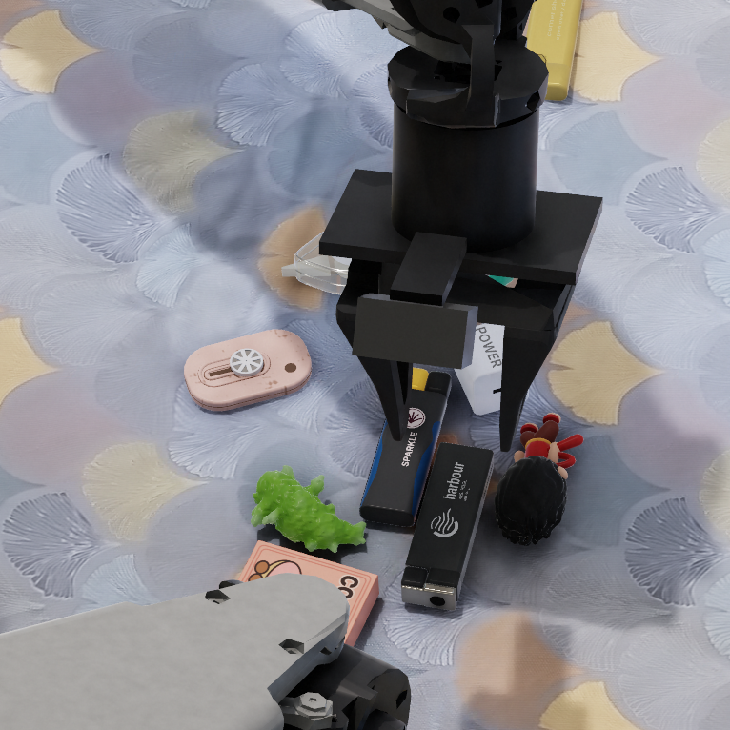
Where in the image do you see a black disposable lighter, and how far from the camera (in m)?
[445,493], 1.603 m

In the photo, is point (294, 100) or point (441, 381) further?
point (294, 100)

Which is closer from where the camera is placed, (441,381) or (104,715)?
(104,715)

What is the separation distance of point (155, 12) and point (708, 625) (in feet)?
1.447

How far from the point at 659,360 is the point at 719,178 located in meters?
0.112

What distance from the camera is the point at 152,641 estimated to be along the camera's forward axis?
3.512 ft

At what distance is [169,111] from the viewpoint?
5.808 feet

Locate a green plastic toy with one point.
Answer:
[296, 517]

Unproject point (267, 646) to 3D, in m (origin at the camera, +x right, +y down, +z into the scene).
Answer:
(-0.028, 0.080, 1.078)

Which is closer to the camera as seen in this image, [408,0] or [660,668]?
[408,0]

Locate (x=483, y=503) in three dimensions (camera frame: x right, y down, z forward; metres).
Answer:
(0.050, 0.059, 1.611)

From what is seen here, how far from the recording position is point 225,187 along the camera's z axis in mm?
1738

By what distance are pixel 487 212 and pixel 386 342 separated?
0.271 ft

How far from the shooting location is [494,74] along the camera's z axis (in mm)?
1422

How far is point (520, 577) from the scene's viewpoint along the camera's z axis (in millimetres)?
1589

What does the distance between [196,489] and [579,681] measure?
0.191 meters

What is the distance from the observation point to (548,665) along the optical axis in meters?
1.559

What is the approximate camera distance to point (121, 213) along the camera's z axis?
1729 millimetres

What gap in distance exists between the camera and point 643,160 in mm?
1739
